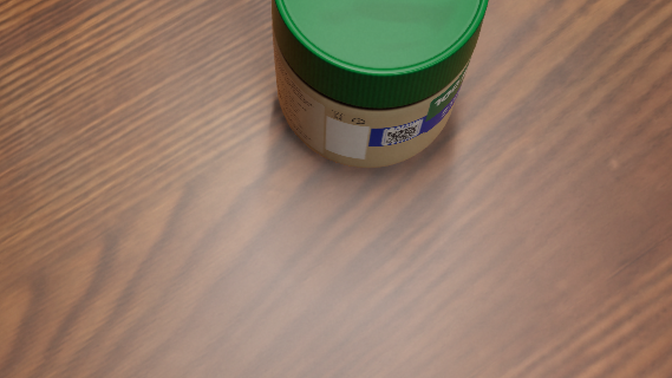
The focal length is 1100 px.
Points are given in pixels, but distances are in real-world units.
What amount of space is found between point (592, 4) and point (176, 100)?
0.17 meters

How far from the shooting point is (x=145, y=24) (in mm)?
423

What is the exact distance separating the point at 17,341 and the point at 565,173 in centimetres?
20.5

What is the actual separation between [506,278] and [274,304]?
3.26 inches

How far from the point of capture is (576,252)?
1.306 feet

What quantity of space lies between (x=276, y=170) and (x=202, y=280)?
4.9 cm

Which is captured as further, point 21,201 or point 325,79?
point 21,201

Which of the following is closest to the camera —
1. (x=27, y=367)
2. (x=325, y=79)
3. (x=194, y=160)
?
(x=325, y=79)

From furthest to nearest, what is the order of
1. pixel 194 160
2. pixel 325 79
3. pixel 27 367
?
pixel 194 160 → pixel 27 367 → pixel 325 79

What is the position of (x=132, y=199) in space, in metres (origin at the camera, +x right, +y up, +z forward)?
(-0.074, -0.004, 0.400)

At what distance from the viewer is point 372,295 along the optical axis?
1.281ft

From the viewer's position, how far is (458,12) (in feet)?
1.09

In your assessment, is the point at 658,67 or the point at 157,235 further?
the point at 658,67

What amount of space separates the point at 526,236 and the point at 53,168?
174 mm

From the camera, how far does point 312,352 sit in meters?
0.38

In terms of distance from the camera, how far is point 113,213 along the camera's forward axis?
0.40 m

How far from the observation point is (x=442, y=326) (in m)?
0.39

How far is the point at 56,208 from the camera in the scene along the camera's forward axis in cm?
39.7

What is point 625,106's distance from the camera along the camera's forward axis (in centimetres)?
41.8

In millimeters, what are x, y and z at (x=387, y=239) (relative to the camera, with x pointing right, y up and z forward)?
(19, -18, 397)

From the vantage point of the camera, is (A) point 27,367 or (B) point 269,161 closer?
(A) point 27,367

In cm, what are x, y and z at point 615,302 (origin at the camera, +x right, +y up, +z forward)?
(9.9, -4.0, 39.2)

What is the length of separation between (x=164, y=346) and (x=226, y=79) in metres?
0.10
